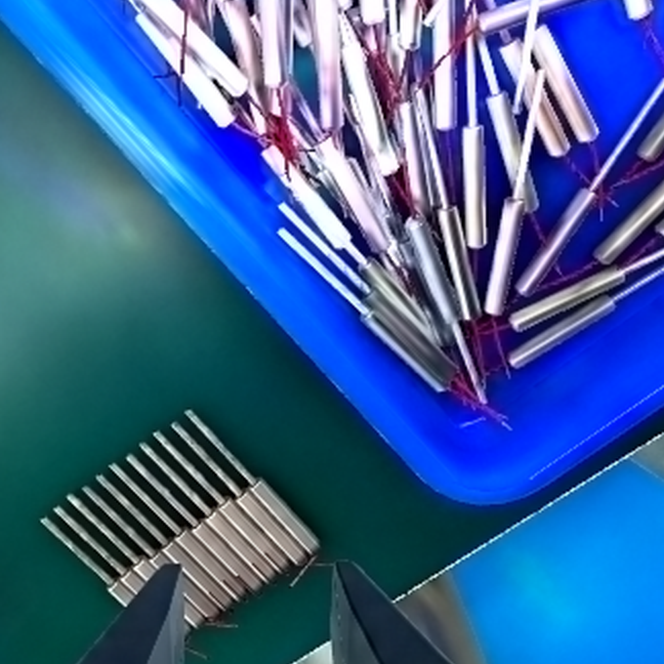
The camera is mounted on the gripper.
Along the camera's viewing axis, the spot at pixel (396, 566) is two hundred seventy-three millimetres out.
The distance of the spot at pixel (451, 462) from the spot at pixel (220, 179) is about one hundred fourteen millimetres.
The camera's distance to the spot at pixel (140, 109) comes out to one hundred eighty-one millimetres.
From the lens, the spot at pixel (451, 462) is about two hundred thirty-two millimetres away.
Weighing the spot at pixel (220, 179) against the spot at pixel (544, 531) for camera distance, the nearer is the spot at pixel (220, 179).
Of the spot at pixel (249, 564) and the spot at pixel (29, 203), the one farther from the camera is the spot at pixel (249, 564).
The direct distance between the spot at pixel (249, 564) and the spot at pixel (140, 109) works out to one hundred sixty-three millimetres.
